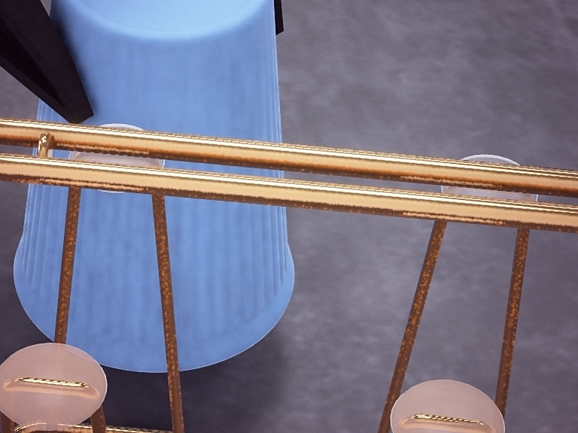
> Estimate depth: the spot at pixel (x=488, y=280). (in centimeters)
62.9 cm
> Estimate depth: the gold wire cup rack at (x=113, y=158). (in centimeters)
44.4 cm
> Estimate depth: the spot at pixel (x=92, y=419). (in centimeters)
40.3 cm
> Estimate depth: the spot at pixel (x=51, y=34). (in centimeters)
50.3 cm
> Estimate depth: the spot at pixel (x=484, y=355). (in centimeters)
60.5 cm
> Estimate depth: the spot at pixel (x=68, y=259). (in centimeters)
46.9 cm
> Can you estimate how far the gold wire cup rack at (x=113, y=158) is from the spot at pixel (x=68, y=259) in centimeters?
3.6 cm
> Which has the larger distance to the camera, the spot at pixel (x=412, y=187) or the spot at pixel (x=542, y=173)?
the spot at pixel (x=412, y=187)
